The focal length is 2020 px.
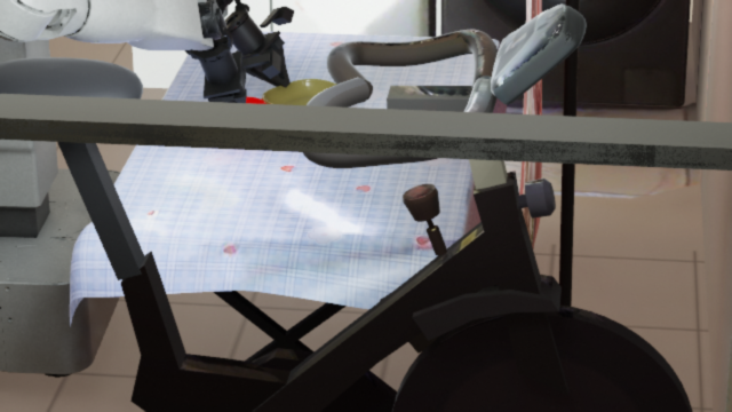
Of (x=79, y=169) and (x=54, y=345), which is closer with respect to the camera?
(x=79, y=169)

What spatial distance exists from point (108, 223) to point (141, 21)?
1.306ft

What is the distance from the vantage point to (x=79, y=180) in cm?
301.3

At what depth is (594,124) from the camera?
2493mm

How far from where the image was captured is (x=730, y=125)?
2.48 meters

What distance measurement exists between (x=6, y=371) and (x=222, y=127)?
140.9 centimetres

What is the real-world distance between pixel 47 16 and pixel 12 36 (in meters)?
0.06

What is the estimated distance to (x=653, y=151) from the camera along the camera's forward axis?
8.160 feet

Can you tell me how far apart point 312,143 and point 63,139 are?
12.36 inches

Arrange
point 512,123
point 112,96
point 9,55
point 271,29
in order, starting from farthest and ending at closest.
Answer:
point 271,29 > point 9,55 > point 112,96 > point 512,123

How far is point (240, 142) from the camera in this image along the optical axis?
99.39 inches

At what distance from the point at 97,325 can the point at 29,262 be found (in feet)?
0.60

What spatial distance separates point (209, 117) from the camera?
252.4 centimetres

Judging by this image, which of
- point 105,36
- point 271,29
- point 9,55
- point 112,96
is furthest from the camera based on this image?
point 271,29

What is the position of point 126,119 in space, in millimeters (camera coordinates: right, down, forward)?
(-298, -107, 2520)

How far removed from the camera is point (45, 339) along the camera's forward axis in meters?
3.71

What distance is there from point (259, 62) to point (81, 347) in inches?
25.58

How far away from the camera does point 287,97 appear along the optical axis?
3800 millimetres

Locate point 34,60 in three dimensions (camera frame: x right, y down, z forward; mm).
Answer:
(-491, -216, 3003)

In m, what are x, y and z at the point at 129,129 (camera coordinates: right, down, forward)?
(-0.293, -0.094, 2.512)

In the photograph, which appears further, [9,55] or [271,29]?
[271,29]

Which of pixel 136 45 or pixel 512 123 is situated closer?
pixel 512 123

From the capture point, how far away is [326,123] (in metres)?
2.50
